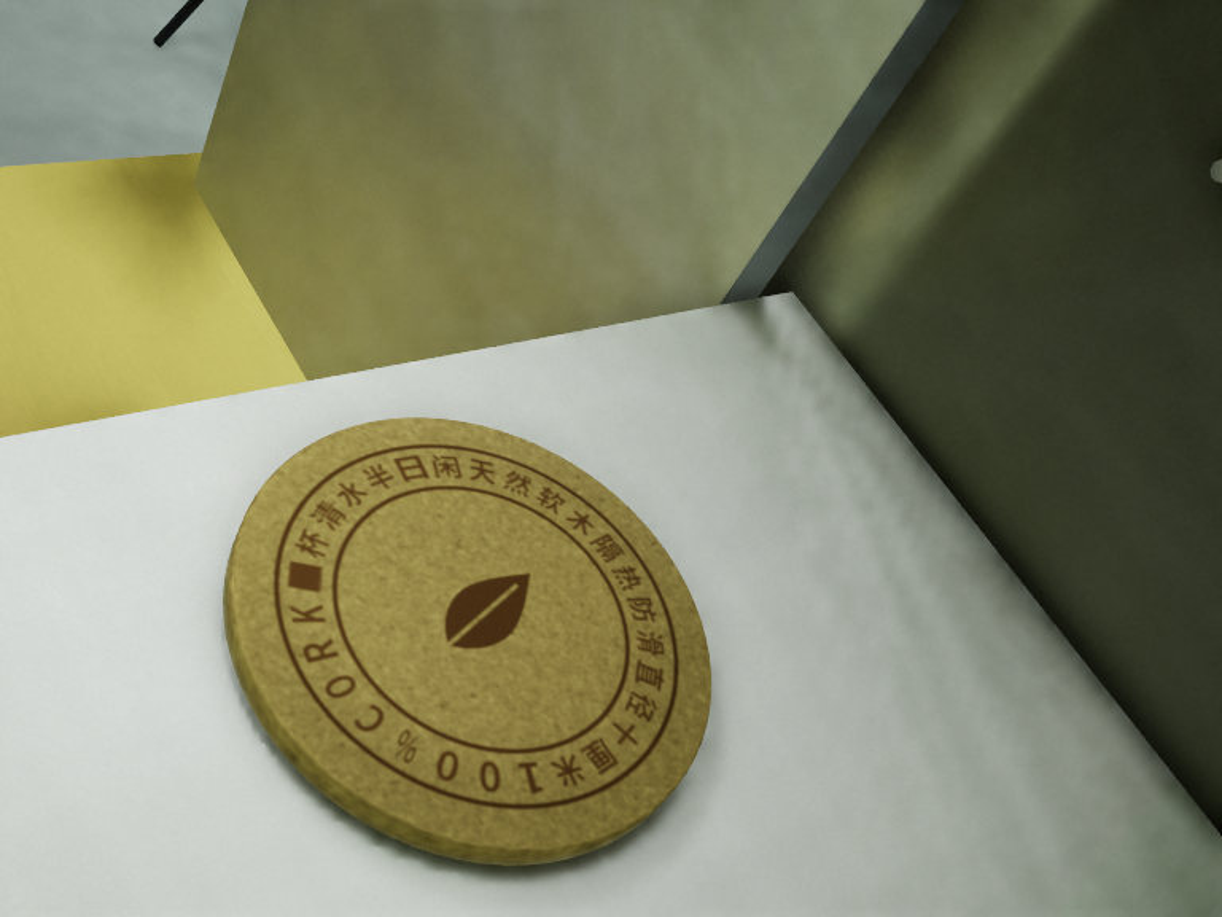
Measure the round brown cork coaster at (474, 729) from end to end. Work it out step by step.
Real span: about 9.8 cm
Edge pixels: (238, 528), (694, 756)
Span in pixels = sqrt((694 - 238)^2 + (756 - 528)^2) = 510 px
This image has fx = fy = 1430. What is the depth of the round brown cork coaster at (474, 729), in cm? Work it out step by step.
Distance from the camera = focal length * real span / span in pixels = 1430 * 9.8 / 510 = 27.5 cm
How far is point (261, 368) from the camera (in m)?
0.76
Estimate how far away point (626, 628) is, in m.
0.29
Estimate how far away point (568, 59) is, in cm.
42.0
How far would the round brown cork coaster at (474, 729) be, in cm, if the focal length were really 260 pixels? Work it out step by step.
Distance from the camera = focal length * real span / span in pixels = 260 * 9.8 / 510 = 5.0 cm
